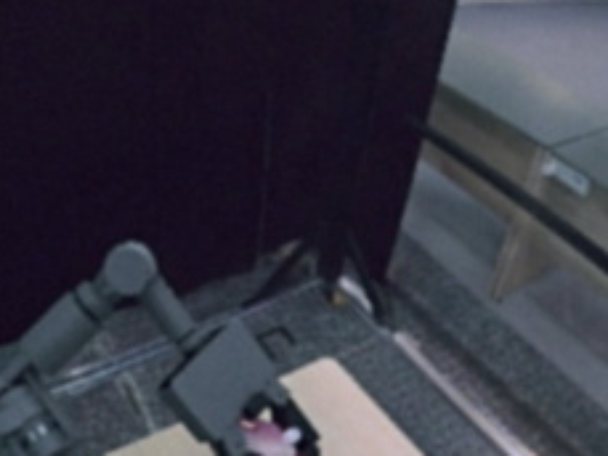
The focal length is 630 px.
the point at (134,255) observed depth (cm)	82.1
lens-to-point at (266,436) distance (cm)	98.5
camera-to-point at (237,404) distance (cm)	91.9
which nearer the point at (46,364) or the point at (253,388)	point at (46,364)
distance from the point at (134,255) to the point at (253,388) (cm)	28.8
